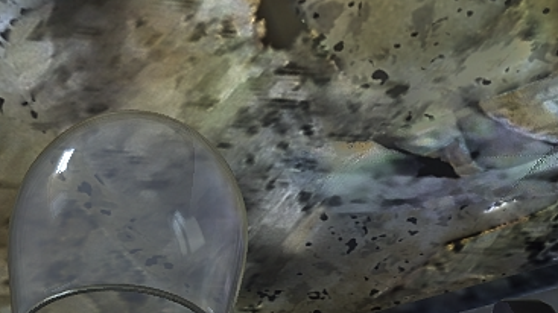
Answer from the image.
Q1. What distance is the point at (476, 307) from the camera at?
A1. about 312 millimeters

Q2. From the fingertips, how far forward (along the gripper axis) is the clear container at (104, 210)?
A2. about 96 millimeters

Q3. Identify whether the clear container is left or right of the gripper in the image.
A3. left

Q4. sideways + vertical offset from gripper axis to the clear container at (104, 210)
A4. left by 25 millimeters; down by 40 millimeters

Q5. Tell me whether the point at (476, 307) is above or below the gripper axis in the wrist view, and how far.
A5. down by 136 millimeters

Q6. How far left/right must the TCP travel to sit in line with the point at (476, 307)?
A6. right by 131 millimeters

